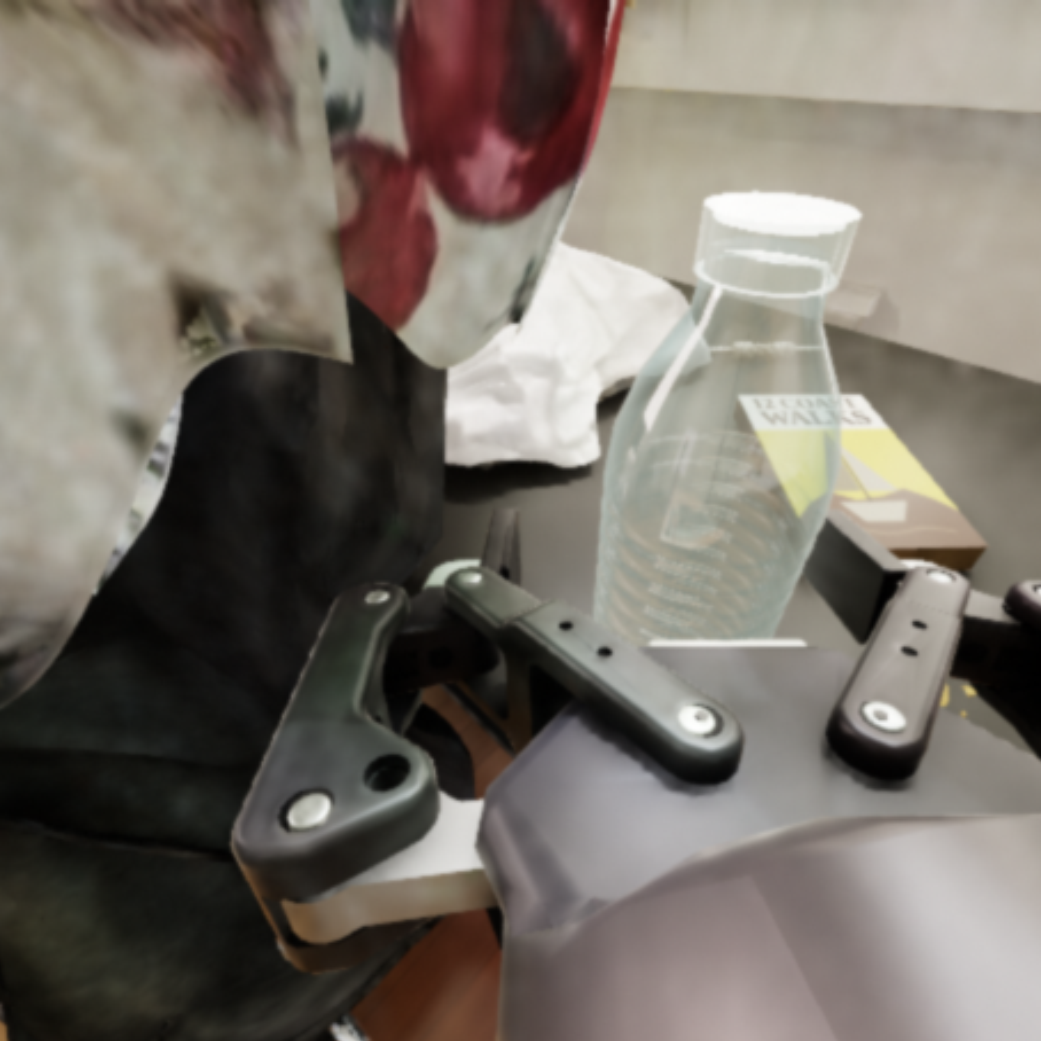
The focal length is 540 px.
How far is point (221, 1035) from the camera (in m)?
0.425
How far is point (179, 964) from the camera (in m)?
0.450
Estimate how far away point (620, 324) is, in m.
0.452
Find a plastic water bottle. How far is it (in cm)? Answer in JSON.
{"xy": [689, 487], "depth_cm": 12.1}
